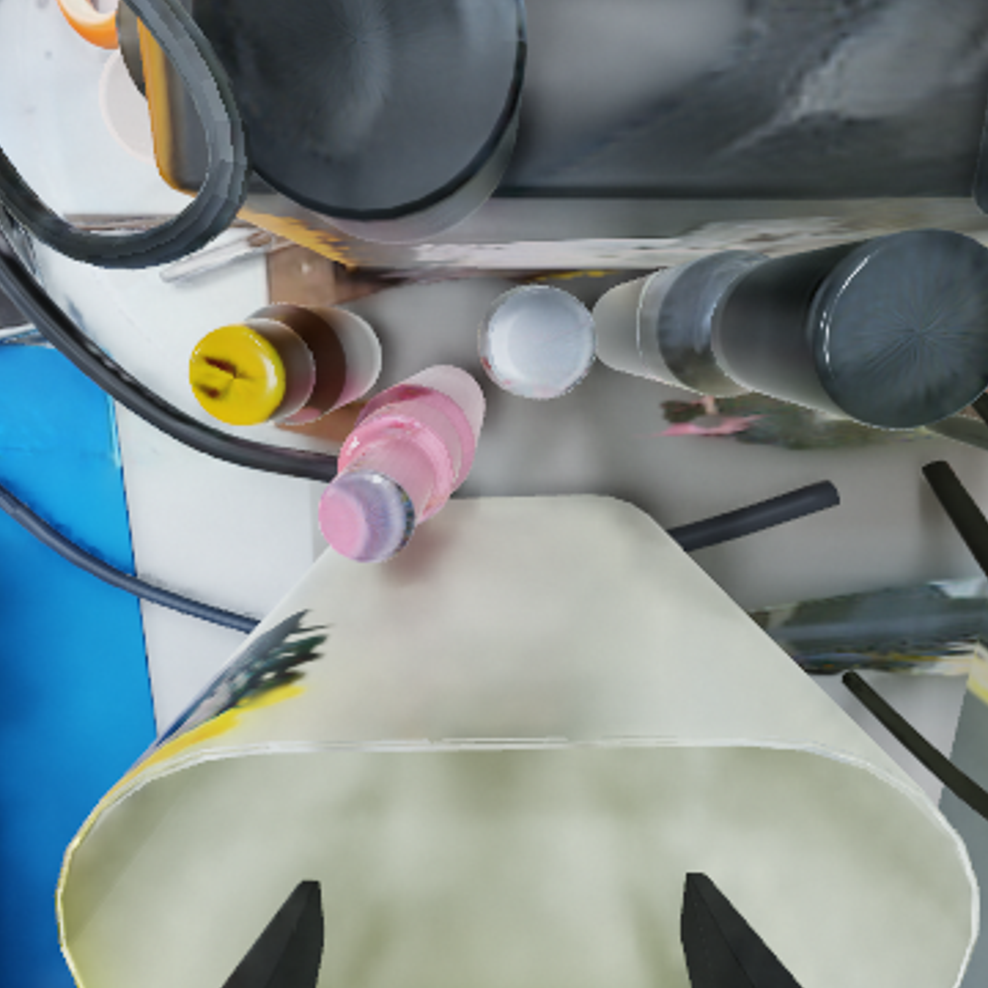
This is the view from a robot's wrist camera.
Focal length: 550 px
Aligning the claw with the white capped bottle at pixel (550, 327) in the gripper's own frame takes 1 inch right and 4 inches up.
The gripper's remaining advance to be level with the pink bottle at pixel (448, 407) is 3 inches.
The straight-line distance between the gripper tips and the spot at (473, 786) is 3 inches.
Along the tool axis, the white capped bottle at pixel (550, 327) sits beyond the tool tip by 3 inches.
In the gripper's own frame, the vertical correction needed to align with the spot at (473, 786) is 2 inches down.
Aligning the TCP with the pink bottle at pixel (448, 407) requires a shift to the left.
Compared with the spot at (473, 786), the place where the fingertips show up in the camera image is lower.
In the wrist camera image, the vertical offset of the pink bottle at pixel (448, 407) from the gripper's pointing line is 3 inches up.
